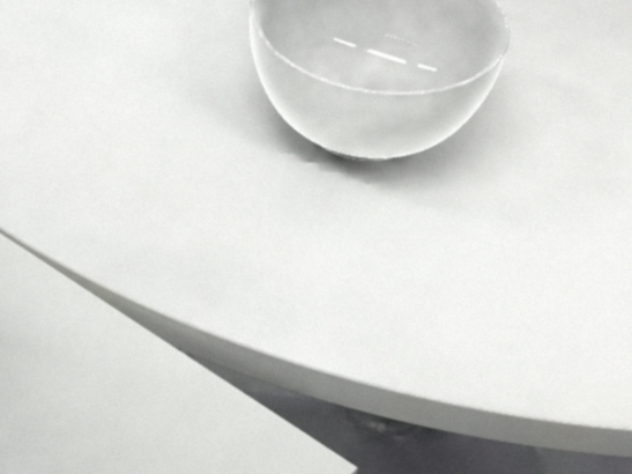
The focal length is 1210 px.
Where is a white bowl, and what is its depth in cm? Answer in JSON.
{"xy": [407, 82], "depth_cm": 77.9}
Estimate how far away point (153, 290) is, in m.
0.652
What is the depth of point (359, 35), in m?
0.790
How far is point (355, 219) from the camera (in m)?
0.703
